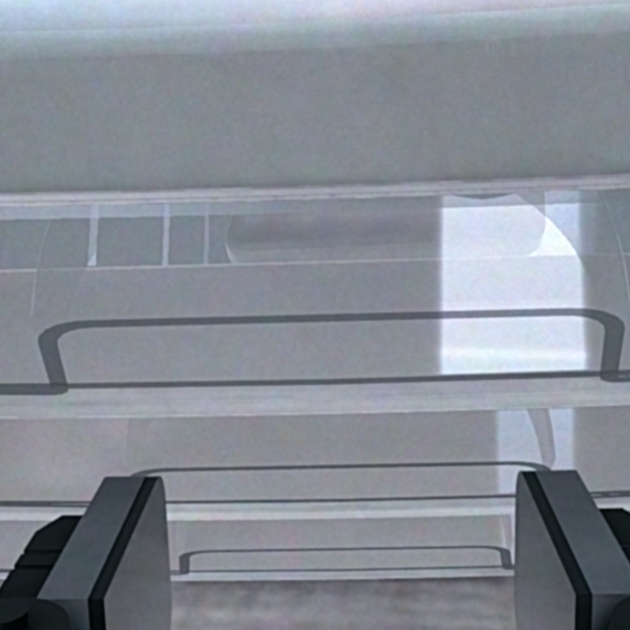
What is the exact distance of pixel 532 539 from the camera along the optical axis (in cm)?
14.2

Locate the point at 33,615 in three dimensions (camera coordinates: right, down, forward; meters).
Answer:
(-0.026, 0.027, 0.114)

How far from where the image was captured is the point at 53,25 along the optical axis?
9.5 cm

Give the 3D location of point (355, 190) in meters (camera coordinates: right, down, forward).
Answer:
(0.004, -0.011, 0.117)

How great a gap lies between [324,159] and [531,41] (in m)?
0.023

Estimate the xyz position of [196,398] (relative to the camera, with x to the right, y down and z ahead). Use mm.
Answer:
(-16, 11, 169)

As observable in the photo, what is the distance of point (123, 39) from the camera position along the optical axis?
3.75 inches

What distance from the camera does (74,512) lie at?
0.745 ft

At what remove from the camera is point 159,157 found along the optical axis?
4.39 inches

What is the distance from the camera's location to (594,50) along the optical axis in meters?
0.098

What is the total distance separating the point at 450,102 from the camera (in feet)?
0.342

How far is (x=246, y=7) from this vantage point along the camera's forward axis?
95mm

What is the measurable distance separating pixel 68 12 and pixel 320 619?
8.25 inches

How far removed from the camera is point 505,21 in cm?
9.5

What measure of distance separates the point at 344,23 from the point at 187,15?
0.039ft

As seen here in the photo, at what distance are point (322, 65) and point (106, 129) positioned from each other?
0.067 ft

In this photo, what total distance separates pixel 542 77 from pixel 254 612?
204 millimetres
